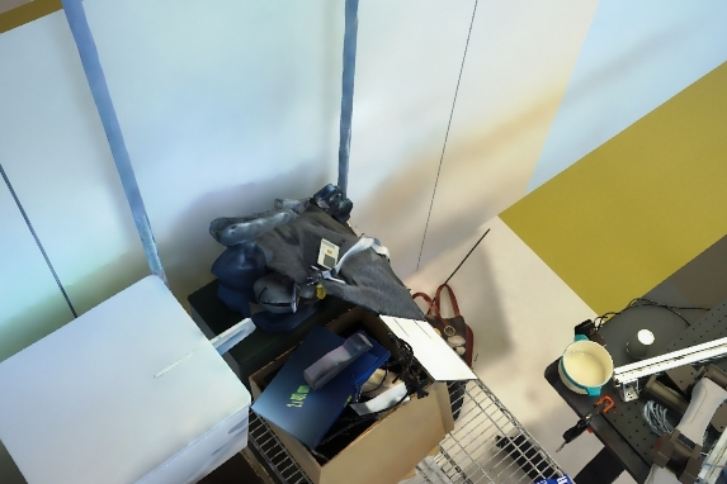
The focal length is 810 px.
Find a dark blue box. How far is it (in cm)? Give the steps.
Pixel: (302, 384)
Endpoints: (278, 426), (355, 331)
Span in pixels = sqrt((355 - 278)^2 + (426 - 331)^2) = 122 px
Physical span: about 25.1 cm
Depth = focal length * physical span / span in pixels = 810 * 25.1 / 122 = 166.6 cm
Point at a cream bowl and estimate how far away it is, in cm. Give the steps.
Pixel: (590, 357)
Endpoints: (570, 389), (600, 344)
Span in pixels = sqrt((600 - 570)^2 + (389 - 344)^2) = 54 px
Physical span: about 13.7 cm
Depth = focal length * physical span / span in pixels = 810 * 13.7 / 54 = 205.5 cm
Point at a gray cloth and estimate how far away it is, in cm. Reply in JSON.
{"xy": [354, 281], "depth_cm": 179.4}
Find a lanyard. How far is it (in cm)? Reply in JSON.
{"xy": [371, 243], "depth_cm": 190.7}
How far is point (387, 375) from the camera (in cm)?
177.4
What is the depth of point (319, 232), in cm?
183.5
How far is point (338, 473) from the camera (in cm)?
170.6
